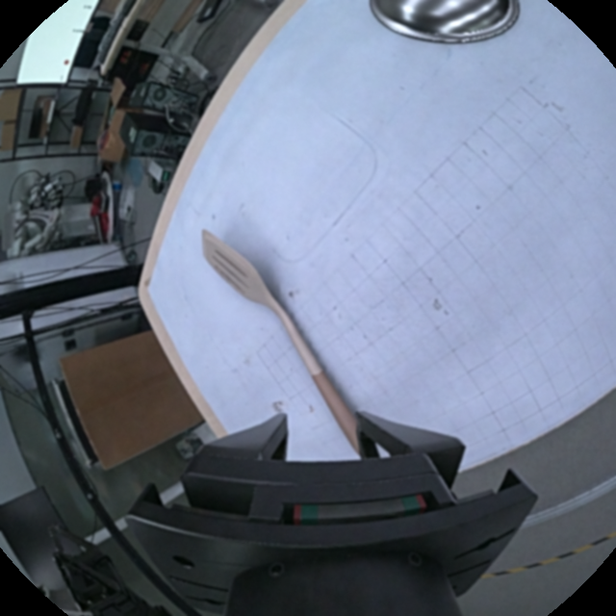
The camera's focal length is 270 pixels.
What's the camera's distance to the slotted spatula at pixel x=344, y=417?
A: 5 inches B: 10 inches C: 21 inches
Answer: B
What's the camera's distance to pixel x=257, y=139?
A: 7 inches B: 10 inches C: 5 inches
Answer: B
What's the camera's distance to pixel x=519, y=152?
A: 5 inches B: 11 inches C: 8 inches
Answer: A
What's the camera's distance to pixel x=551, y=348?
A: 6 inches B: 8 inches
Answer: A
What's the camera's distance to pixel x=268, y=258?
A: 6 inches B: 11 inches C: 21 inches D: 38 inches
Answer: B
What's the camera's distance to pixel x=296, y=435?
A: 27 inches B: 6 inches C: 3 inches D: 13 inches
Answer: D
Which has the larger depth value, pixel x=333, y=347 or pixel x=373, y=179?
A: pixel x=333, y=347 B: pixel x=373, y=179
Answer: A
